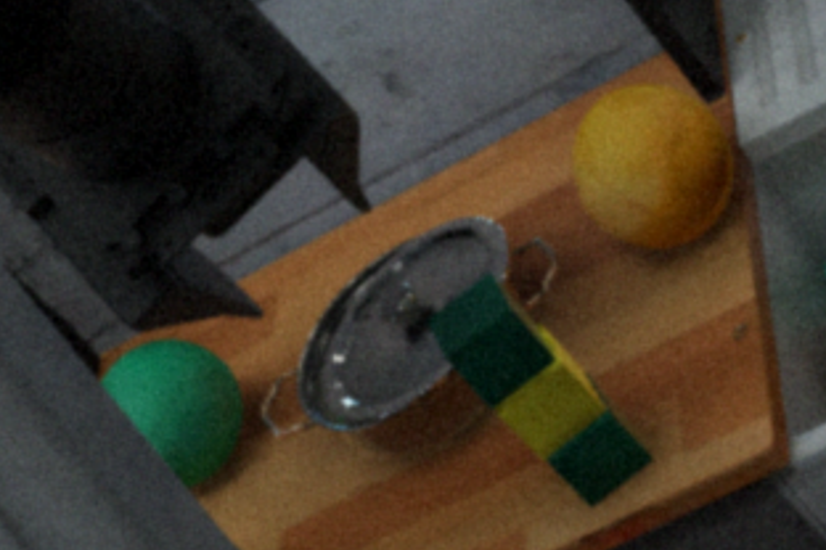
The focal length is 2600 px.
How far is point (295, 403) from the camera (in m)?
1.101
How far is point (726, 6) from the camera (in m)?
1.103
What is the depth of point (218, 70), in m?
0.806
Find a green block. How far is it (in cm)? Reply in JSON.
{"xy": [610, 466], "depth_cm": 93.9}
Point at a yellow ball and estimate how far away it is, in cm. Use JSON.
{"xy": [679, 157], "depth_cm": 98.4}
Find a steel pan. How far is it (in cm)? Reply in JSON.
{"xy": [414, 427], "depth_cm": 101.0}
